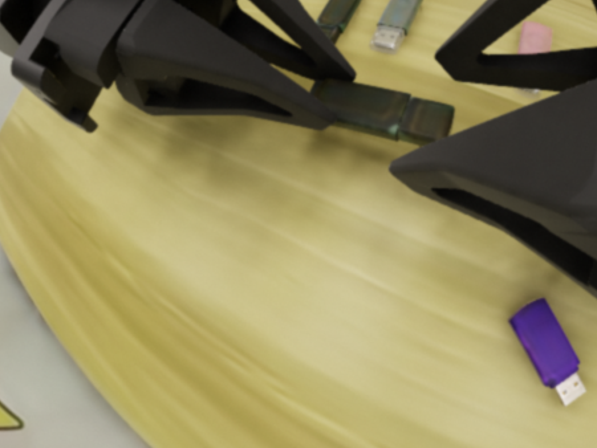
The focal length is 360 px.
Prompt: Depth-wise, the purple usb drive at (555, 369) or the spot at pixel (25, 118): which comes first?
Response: purple usb drive at (555, 369)

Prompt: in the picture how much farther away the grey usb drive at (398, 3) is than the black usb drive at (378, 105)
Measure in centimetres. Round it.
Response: 6

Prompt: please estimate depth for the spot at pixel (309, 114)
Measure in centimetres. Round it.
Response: 12

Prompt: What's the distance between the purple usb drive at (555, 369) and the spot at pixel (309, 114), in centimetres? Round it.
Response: 14

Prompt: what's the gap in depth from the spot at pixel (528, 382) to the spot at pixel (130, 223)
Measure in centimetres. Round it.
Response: 10

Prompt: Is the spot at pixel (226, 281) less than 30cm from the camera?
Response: yes

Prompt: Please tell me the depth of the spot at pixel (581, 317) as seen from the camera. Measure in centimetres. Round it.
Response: 12

